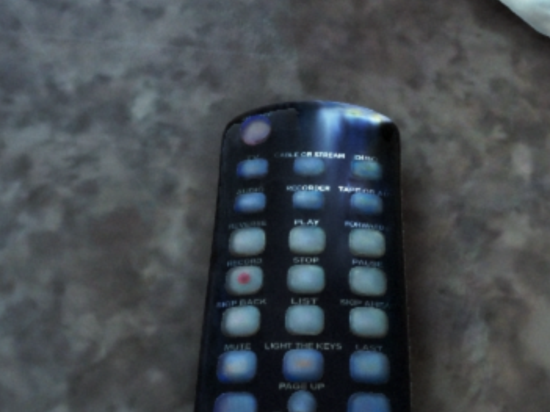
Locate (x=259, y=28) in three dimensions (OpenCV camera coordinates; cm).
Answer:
(-0.5, -5.8, 20.1)

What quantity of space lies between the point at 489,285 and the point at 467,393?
0.096 feet

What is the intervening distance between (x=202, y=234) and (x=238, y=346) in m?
0.046

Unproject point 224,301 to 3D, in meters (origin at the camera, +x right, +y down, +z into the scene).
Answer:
(-0.011, 0.022, 0.143)

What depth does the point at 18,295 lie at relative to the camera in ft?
0.567

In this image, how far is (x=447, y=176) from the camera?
172 millimetres

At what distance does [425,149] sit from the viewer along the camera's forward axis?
0.176 m

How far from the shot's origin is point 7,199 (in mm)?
185

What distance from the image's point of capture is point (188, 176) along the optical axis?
18.2 centimetres

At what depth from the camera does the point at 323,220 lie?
14.6 cm

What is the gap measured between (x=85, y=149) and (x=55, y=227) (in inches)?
1.01

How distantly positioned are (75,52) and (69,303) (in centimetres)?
8.4

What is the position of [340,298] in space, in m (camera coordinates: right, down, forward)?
(0.015, 0.021, 0.137)

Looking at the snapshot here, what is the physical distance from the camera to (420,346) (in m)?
0.153

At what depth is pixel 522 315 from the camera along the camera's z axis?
0.502 feet

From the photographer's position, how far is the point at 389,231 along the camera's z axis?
14.7 centimetres

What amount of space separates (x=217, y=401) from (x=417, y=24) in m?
0.134
